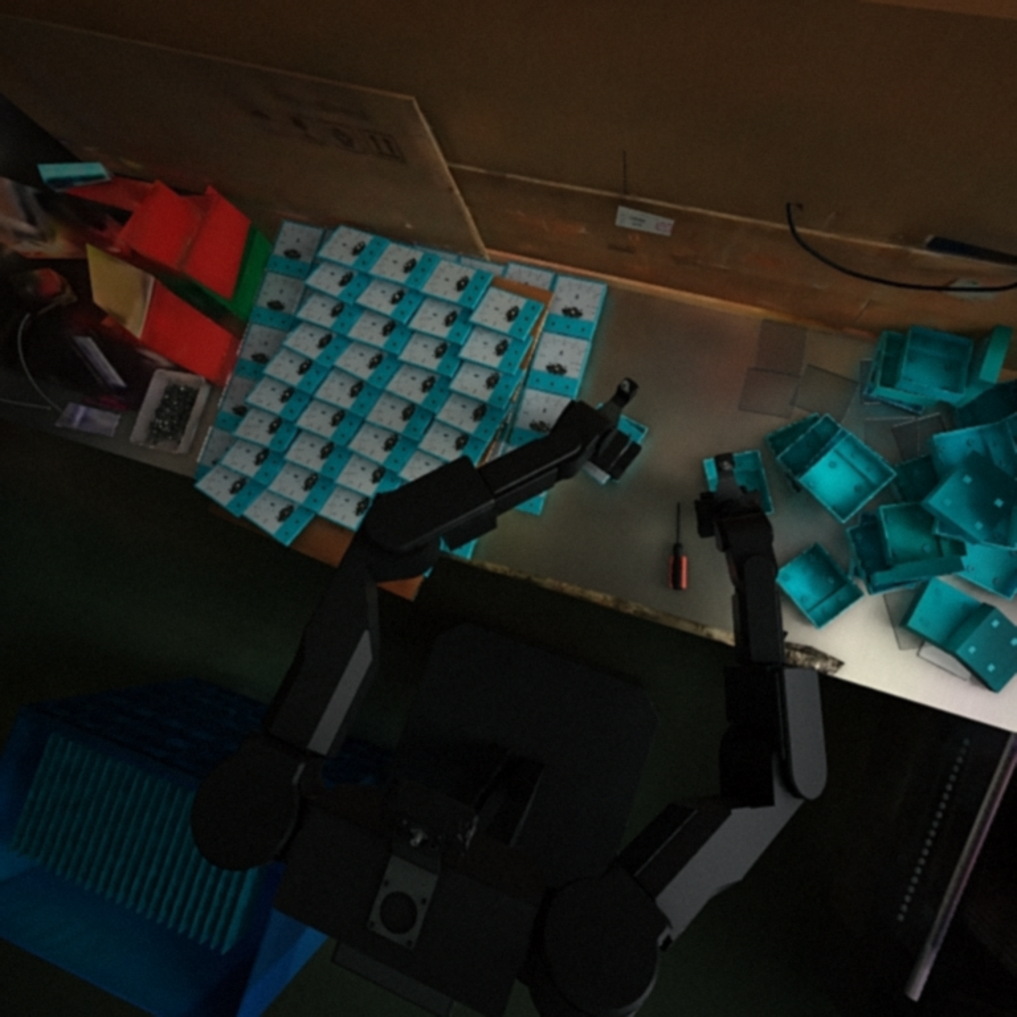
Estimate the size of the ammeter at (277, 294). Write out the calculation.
Real size ≈ 11.3 cm
Edges: (269, 325), (284, 273)
Size in the image = sqrt((284 - 269)^2 + (325 - 273)^2) = 54 px
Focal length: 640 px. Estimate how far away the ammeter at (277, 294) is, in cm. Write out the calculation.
Depth = focal length * real size / size in the image = 640 * 11.3 / 54 = 133.9 cm
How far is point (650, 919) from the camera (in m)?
0.652
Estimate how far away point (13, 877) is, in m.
1.545
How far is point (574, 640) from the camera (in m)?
1.869
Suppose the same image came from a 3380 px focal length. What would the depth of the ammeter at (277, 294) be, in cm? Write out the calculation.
Depth = focal length * real size / size in the image = 3380 * 11.3 / 54 = 707.3 cm
